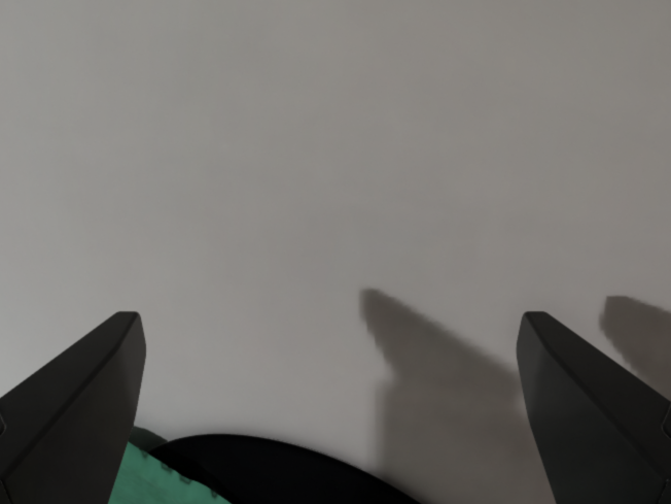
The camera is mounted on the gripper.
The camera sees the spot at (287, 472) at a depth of 270 mm.
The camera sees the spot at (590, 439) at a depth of 118 mm.
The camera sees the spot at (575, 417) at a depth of 122 mm.
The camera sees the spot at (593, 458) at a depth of 117 mm.
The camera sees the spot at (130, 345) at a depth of 139 mm.
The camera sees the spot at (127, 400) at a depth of 137 mm.
